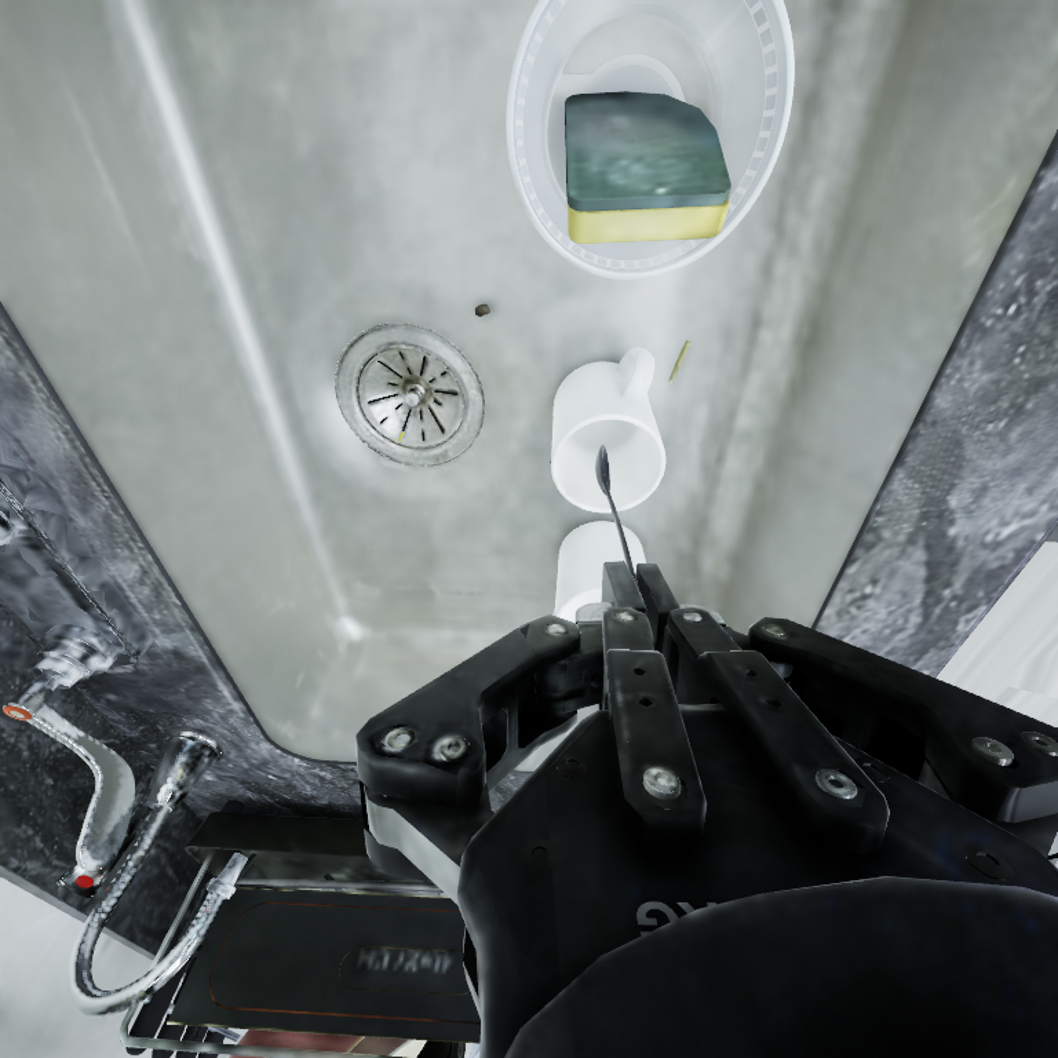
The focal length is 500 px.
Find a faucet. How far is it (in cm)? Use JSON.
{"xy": [182, 770], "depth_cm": 38.6}
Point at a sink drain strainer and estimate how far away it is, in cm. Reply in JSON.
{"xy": [423, 416], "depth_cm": 40.5}
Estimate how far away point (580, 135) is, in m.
0.238
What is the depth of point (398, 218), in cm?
30.1
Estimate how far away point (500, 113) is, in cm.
26.8
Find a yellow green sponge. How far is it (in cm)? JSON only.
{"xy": [672, 148], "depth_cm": 22.9}
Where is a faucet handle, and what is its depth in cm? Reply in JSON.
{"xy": [105, 820], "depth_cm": 30.3}
